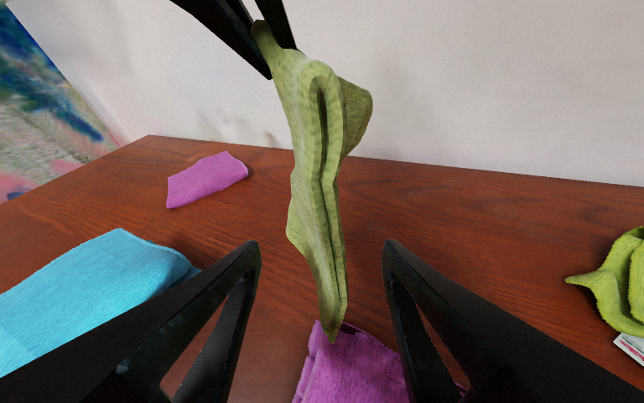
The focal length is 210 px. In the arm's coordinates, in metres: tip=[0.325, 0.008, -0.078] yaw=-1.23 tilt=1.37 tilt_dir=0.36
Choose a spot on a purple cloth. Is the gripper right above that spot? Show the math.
Purple cloth: pixel (207, 183)
Where the gripper would land: (324, 267)
Offset right in the image ≈ -0.240 m
Offset up in the image ≈ 0.260 m
Image right, in the arm's axes = (cos(yaw), sin(yaw)) = (cos(-1.23), sin(-1.23)) = (0.334, -0.942)
Image up, in the arm's axes = (-sin(yaw), cos(yaw)) = (0.942, 0.334)
Move = offset right · image right + offset up · image up = -0.240 · (0.334, -0.942) + 0.260 · (0.942, 0.334) = (0.165, 0.313) m
Goal = tip + move = (0.325, 0.008) + (0.165, 0.313) = (0.490, 0.321) m
Distance to move = √(0.165² + 0.313²) = 0.354 m
Lined up (within 0.02 m)? 0.354 ≥ 0.02, so no
